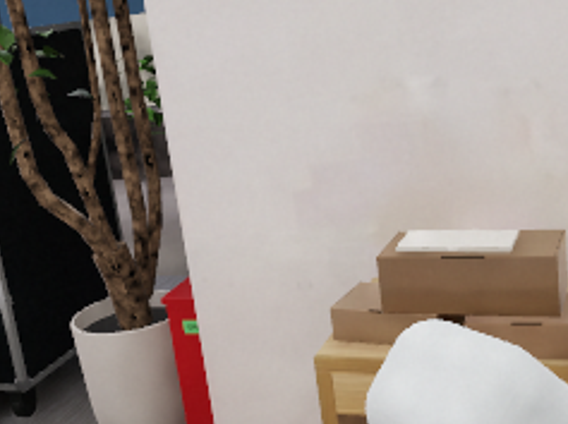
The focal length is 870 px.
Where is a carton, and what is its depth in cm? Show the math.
Pixel: (521, 283)
Opposite edges: (379, 273), (567, 273)
Apparent size = 567 − 379 = 188 px
Actual size ≈ 29.3 cm
Distance from the camera = focal length × actual size ÷ apparent size = 870 × 29.3 ÷ 188 = 135.6 cm
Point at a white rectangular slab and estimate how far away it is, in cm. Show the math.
Pixel: (497, 238)
Opposite edges: (400, 240), (515, 240)
Apparent size = 515 − 400 = 115 px
Actual size ≈ 18.4 cm
Distance from the camera = focal length × actual size ÷ apparent size = 870 × 18.4 ÷ 115 = 139.2 cm
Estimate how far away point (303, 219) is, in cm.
209.7
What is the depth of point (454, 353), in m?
0.682
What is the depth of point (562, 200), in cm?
187.6
